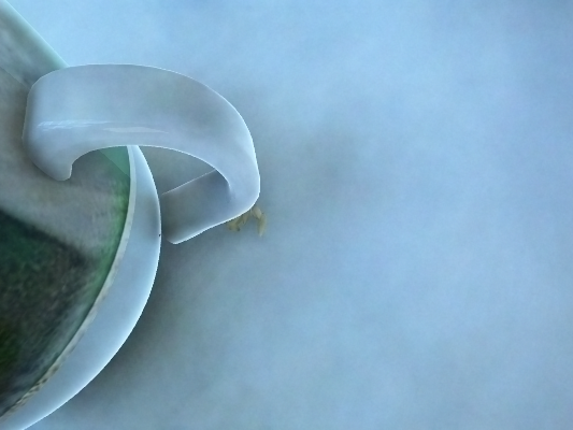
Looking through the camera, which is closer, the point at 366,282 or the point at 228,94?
the point at 366,282

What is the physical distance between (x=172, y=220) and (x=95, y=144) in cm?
4.8

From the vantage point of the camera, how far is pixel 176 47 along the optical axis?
0.196 metres

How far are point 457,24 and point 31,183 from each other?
0.152 meters

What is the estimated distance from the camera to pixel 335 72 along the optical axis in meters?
0.162

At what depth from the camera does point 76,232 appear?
0.087 metres

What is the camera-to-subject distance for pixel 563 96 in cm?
13.2

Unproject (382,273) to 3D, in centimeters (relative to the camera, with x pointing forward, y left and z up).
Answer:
(12.4, -2.9, -1.8)

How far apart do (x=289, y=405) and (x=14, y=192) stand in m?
0.088

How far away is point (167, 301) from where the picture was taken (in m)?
0.140

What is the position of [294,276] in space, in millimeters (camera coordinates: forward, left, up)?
(131, -2, -20)

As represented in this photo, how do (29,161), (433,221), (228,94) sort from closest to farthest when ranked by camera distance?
(29,161) → (433,221) → (228,94)

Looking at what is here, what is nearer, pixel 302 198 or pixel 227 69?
pixel 302 198

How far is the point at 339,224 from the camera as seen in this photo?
5.30 inches

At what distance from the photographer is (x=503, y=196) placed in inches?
4.88

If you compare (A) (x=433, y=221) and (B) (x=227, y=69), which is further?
(B) (x=227, y=69)

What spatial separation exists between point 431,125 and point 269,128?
59 millimetres

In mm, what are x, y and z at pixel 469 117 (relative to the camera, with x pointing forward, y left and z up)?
(138, -61, 32)

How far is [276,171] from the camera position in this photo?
15.0cm

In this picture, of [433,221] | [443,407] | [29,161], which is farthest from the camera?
[433,221]

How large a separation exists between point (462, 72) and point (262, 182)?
80 millimetres

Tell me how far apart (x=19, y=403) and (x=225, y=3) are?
0.184m

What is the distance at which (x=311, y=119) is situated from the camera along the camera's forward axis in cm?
15.5
